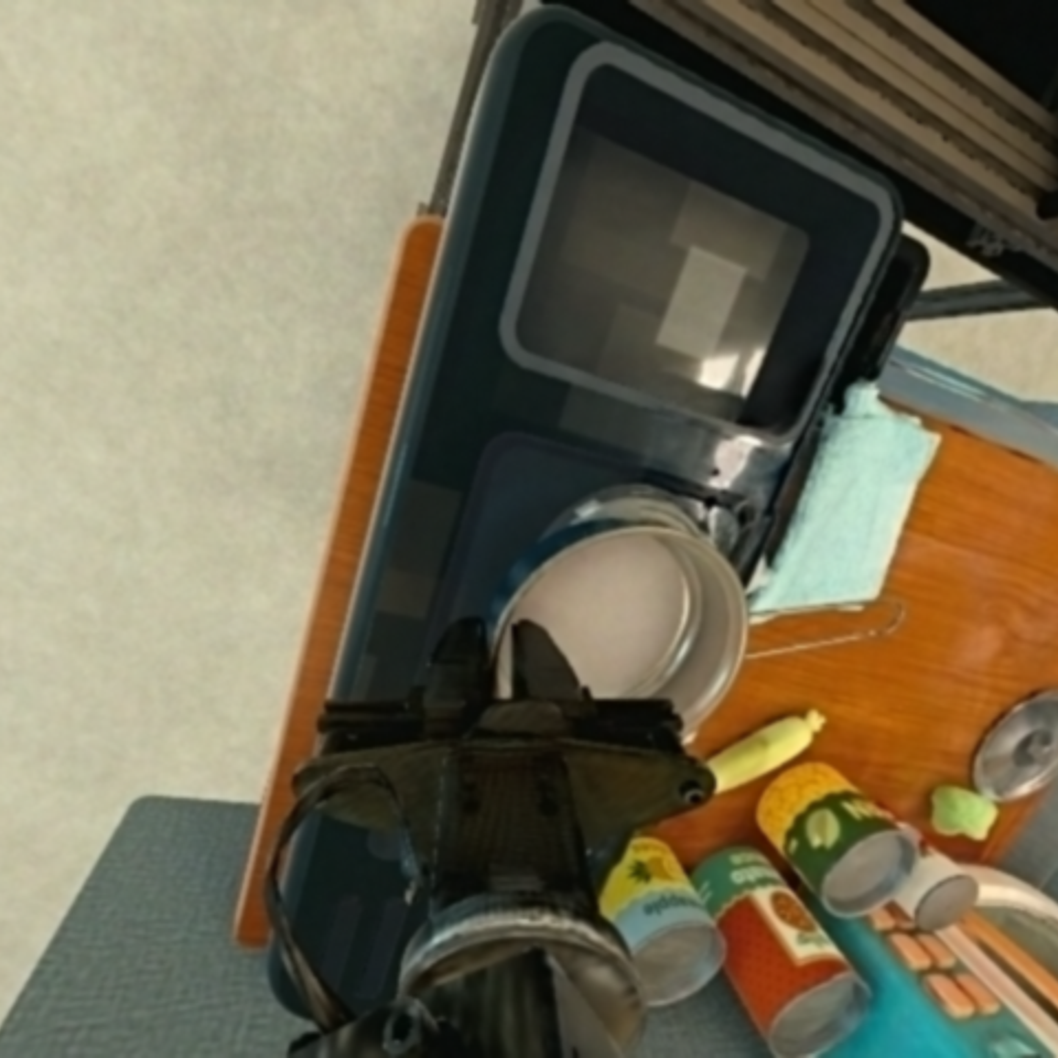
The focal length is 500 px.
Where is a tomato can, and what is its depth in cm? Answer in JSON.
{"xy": [772, 986], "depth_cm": 28.3}
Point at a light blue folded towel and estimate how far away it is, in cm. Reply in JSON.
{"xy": [814, 552], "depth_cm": 27.0}
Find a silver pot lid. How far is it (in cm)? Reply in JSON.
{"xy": [1010, 770], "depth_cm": 37.8}
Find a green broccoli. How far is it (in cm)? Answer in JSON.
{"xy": [962, 818], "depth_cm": 35.2}
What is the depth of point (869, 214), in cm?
19.7
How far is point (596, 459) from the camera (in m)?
0.205
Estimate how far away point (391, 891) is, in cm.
25.2
